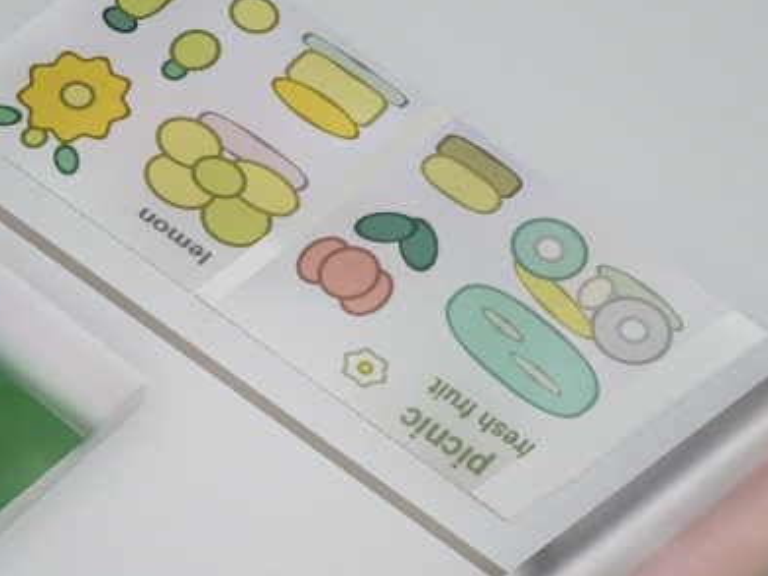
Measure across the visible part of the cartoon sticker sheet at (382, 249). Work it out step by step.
True size ~ 14.3 cm
Opposite edges: (40, 11), (641, 430)
Apparent size = sqrt((641 - 40)**2 + (430 - 11)**2) = 733 px
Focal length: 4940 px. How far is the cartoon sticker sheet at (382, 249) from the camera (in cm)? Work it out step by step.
Depth = focal length * true size / apparent size = 4940 * 14.3 / 733 = 96.4 cm
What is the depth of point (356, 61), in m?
0.951
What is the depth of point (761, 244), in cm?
94.0
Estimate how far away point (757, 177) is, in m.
0.949
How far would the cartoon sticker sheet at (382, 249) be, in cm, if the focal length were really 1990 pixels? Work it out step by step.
Depth = focal length * true size / apparent size = 1990 * 14.3 / 733 = 38.8 cm
